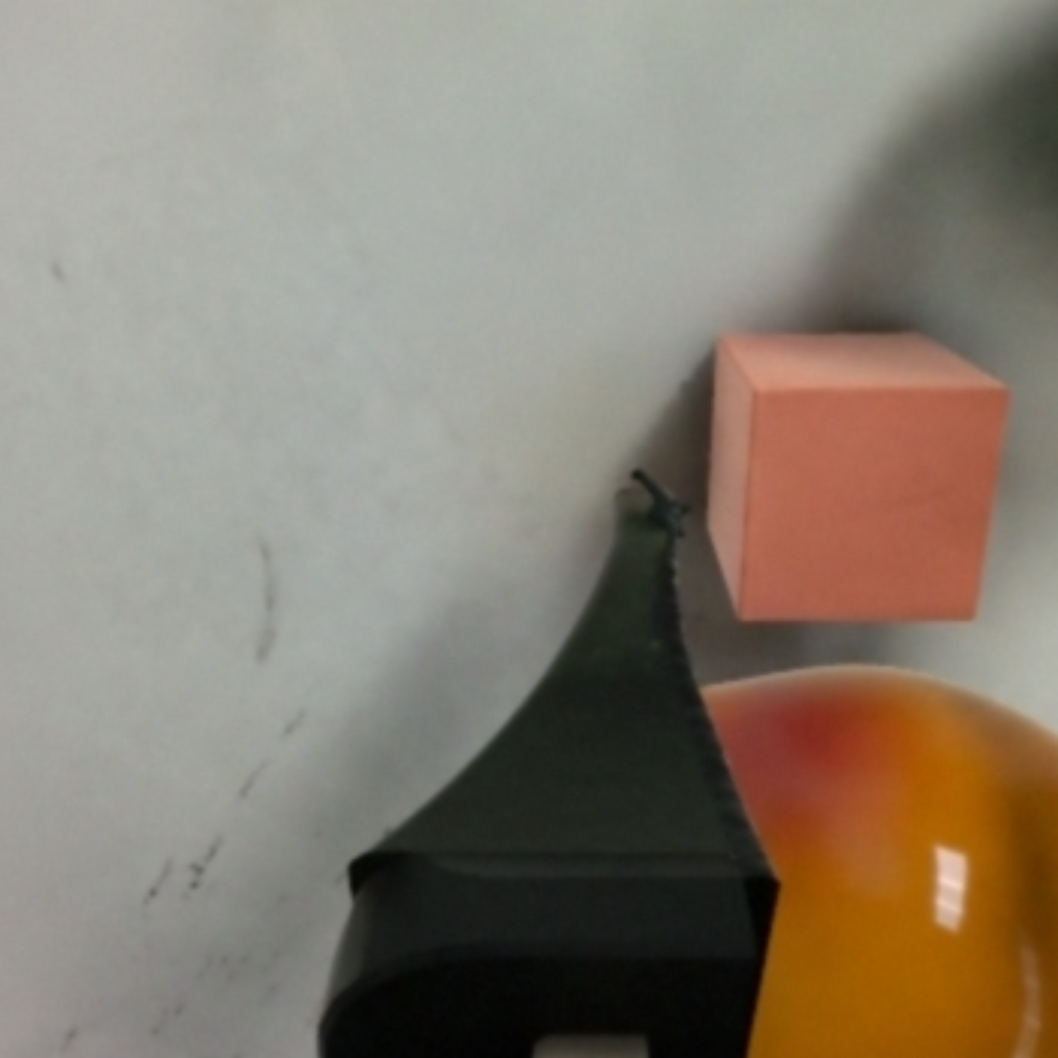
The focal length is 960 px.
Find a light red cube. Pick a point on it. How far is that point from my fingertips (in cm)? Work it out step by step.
Where the fingertips would meet: pixel (913, 546), depth ≈ 12.1 cm
Light red cube: pixel (827, 426), depth ≈ 12.7 cm
Forward = object depth - fingertip depth = 12.7 - 12.1 = 0.6 cm
Right of the fingertips ≈ -0.9 cm
Down from the fingertips ≈ -1.5 cm
Total distance = √(forward² + right² + down²) = √(0.6² + (-0.9)² + (-1.5)²) = 1.8 cm
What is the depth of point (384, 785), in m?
0.188
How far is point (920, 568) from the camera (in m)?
0.134
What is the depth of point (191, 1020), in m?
0.207
